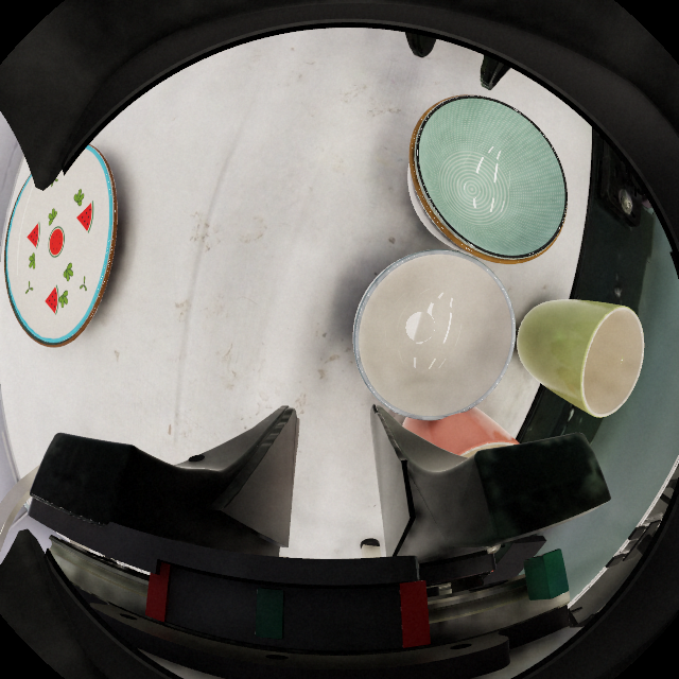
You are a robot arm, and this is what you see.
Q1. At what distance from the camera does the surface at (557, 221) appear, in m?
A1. 0.16

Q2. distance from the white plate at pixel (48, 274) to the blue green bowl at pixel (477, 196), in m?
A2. 0.42

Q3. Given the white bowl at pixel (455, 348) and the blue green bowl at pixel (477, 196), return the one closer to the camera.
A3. blue green bowl

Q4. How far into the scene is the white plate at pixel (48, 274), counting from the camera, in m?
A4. 0.21

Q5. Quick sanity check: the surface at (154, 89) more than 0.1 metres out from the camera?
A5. yes

